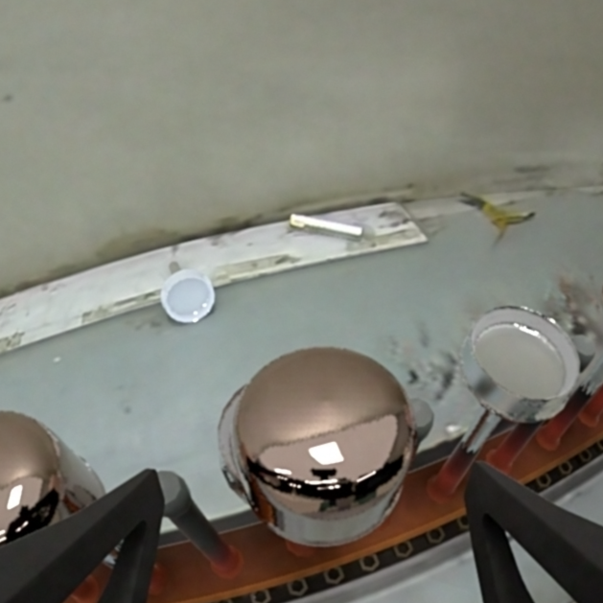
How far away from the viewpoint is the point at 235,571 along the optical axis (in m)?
0.229

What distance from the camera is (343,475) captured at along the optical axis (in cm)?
9.6

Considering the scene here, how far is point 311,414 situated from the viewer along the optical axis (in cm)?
10.6

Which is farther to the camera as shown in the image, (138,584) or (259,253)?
(259,253)

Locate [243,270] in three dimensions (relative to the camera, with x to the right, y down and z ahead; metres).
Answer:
(-0.064, -0.035, 0.480)

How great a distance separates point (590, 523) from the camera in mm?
61

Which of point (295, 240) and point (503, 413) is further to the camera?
point (295, 240)

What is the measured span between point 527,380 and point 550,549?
112mm

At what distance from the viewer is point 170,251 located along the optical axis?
512 millimetres

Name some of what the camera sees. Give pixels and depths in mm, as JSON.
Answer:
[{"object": "shiny brown cap", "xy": [335, 443], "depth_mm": 100}, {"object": "short rod", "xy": [310, 225], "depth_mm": 520}, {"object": "white round holder", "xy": [182, 298], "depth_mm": 424}, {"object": "white strip", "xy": [218, 262], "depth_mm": 493}]

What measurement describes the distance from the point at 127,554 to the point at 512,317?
0.582 ft

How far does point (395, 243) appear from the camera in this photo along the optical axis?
51.1 cm

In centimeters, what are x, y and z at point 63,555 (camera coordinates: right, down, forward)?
(-4.3, 4.5, 5.9)

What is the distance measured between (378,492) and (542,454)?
0.828ft

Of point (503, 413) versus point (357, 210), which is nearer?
point (503, 413)

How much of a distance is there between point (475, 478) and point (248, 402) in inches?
2.54

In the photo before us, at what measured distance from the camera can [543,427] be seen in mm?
291

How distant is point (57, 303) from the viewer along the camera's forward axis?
0.453 meters
